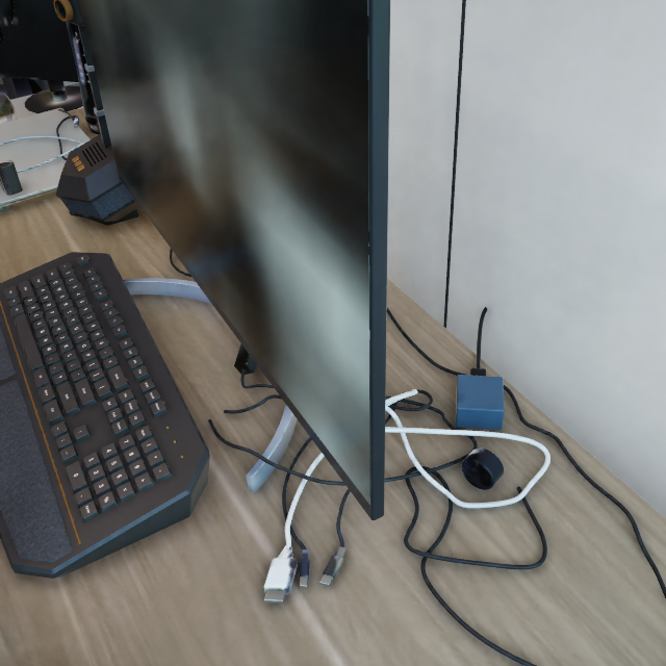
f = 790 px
How far from the camera would you say the black monitor at pixel (182,83) is?
=> 28 inches.
From the camera, how far is the black puck at pixel (481,467)?
=> 30 inches.
Camera-wise, the small blue box at pixel (489,405) or the black cables at pixel (500,565), which is closer?
=> The black cables.
Which is nearer in depth, the small dark grey block at pixel (8,183) or the white cable at pixel (528,487)?
=> The white cable.
Which is at a greater distance from the camera, pixel (210,318) or pixel (287,301)?
=> Pixel (210,318).
For this image, determine the depth of pixel (292,263).
=> 24 inches.
Camera-to-pixel (157,285) range?
=> 42 inches.
